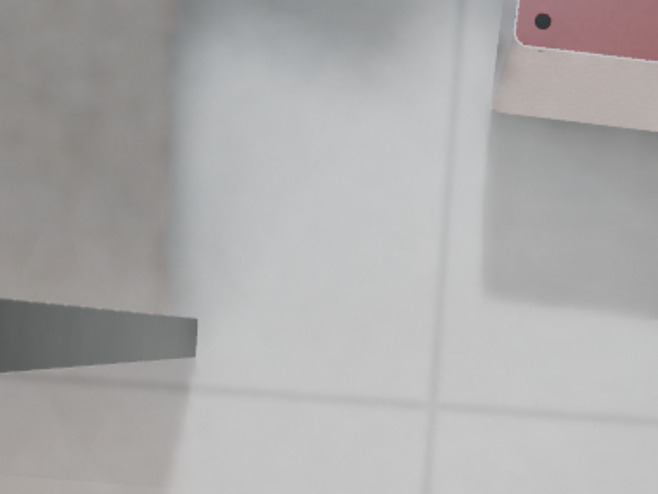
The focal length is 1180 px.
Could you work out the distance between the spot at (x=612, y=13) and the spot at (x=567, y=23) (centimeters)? 3 cm
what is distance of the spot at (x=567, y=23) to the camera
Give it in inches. 35 in
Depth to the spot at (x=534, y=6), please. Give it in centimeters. 89 cm
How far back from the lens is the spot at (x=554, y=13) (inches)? 35 in
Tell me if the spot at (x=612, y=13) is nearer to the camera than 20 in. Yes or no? No
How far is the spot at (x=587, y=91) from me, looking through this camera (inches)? 39 in
